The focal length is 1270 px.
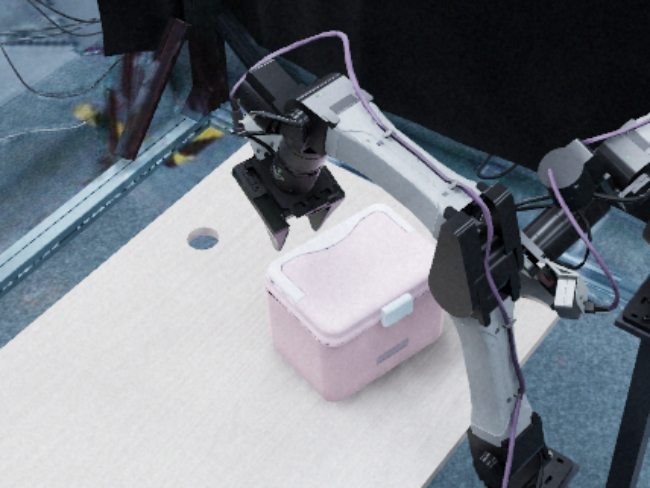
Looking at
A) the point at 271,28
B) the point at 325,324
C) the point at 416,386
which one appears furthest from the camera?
the point at 271,28

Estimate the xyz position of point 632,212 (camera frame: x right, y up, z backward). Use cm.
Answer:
(63.6, 6.6, -258.7)

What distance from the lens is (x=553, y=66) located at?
2.405 m

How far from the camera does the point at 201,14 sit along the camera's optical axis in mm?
2889

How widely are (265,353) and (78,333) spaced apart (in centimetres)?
26.6

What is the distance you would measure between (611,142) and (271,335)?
1.773 ft

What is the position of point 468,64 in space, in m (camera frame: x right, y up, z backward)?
(0.286, 0.357, -2.508)

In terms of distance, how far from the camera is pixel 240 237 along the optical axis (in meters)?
1.939

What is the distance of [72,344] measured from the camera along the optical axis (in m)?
1.799

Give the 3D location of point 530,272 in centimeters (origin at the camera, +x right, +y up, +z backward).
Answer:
(24.6, -3.5, -150.6)

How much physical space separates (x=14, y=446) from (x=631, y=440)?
999 mm

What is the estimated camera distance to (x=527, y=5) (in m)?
2.357

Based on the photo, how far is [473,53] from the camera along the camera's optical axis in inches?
97.82

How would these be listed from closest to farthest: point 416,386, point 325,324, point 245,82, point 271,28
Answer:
1. point 245,82
2. point 325,324
3. point 416,386
4. point 271,28

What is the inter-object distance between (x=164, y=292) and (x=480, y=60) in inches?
36.59

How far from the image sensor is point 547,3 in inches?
91.81

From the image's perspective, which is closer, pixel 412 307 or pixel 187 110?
pixel 412 307

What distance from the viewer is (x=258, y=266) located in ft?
6.219

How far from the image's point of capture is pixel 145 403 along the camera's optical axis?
1.723 meters

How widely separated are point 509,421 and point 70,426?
0.598 metres

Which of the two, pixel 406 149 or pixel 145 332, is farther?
pixel 145 332

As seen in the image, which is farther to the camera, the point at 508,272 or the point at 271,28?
the point at 271,28

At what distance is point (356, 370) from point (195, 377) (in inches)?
8.96
